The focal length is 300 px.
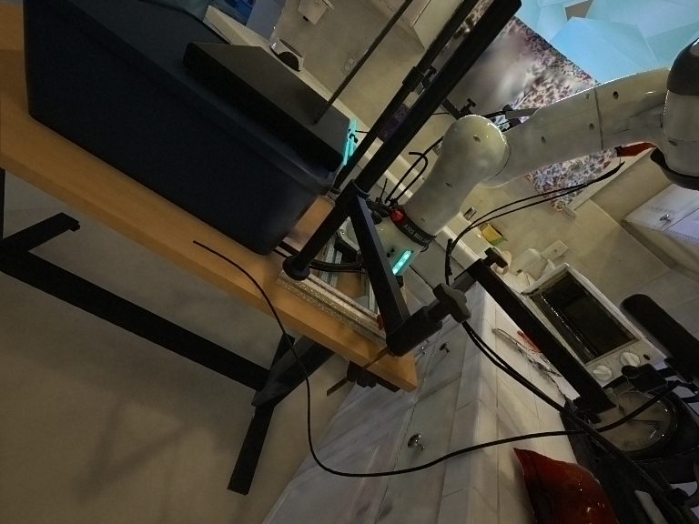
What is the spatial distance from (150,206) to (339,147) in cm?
34.5

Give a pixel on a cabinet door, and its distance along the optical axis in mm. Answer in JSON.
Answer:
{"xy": [663, 206], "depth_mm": 1196}

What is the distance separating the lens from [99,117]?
0.459 m

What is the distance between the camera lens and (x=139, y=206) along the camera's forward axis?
19.13 inches

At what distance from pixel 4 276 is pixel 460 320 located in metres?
1.437

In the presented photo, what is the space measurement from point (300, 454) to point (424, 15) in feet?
6.406

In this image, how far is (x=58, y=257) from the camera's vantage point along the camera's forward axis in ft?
3.663

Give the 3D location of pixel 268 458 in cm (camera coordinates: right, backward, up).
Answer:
(-29.7, -108.6, -72.5)

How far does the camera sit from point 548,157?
54.7 cm

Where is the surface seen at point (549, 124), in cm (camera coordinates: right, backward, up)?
(35.2, -51.9, 24.3)

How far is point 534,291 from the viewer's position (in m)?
1.061

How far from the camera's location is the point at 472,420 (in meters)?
0.445

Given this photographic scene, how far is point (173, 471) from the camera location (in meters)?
0.903

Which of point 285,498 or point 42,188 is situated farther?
point 285,498

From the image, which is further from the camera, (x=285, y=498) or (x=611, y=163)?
(x=611, y=163)

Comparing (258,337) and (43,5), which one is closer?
(43,5)

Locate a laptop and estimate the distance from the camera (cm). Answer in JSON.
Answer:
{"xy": [321, 141], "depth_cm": 51.3}

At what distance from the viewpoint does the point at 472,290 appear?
1115mm

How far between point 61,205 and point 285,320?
1.380m
